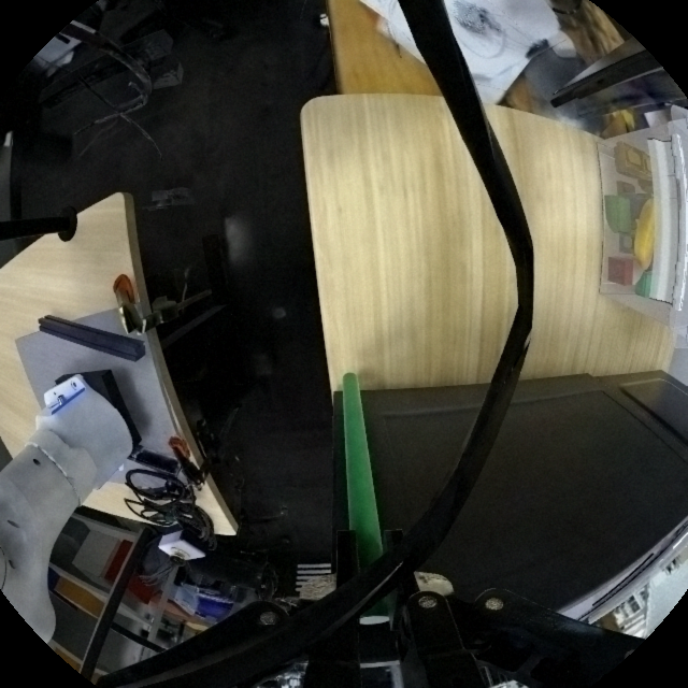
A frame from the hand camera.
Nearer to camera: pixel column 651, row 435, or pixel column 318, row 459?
Pixel column 651, row 435 is closer to the camera.
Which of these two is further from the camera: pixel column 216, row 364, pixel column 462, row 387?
I'd go with pixel column 216, row 364.
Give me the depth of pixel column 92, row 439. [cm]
Close to 28.6 centimetres.
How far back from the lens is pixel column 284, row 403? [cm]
Depth: 134.7 centimetres.
